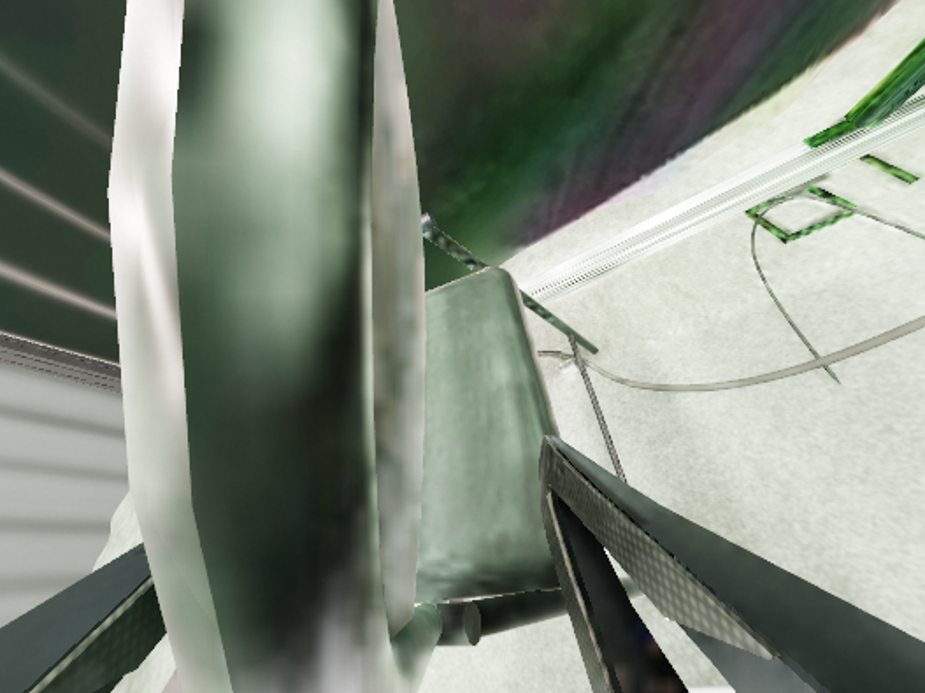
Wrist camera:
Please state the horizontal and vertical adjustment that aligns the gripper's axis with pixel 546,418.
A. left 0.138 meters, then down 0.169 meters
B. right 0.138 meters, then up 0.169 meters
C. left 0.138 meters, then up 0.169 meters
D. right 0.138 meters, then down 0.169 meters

D

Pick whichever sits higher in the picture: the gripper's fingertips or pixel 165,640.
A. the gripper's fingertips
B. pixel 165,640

A

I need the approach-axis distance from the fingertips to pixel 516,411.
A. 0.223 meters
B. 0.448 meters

A

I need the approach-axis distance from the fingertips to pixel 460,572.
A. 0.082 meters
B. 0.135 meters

B

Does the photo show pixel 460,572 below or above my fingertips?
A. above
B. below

B

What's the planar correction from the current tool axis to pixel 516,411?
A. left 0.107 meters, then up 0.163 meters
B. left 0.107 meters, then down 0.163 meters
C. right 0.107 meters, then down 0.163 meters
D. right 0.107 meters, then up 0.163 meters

C

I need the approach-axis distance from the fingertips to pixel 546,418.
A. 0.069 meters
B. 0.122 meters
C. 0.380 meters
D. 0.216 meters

D

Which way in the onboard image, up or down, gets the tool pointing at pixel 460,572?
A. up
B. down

B

